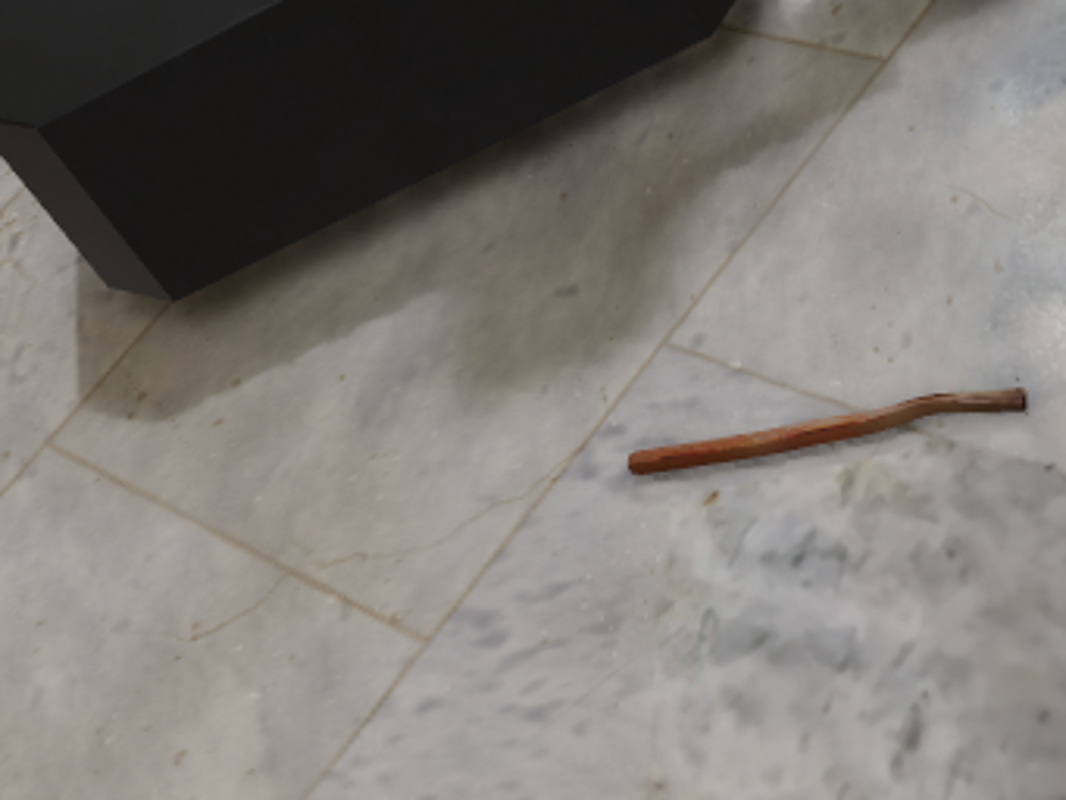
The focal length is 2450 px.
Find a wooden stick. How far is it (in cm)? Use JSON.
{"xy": [951, 404], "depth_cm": 157.0}
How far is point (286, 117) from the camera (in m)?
1.897
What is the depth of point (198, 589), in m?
1.809
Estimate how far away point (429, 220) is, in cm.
197.6
